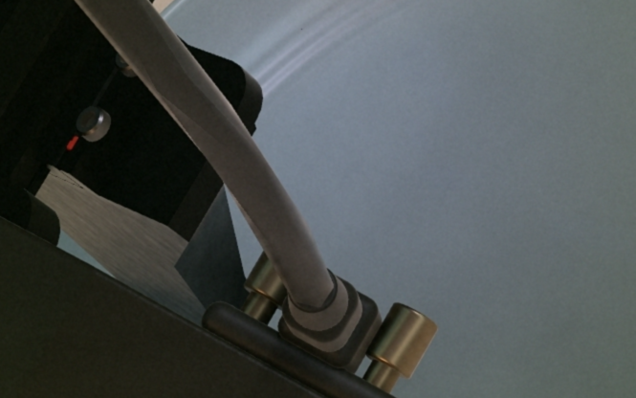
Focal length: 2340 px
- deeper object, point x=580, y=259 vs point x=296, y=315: point x=580, y=259
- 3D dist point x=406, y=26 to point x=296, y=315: 24.5 cm
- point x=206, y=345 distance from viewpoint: 31.7 cm
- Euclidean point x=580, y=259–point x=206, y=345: 16.4 cm
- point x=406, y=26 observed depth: 54.1 cm
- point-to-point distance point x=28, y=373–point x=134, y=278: 10.3 cm
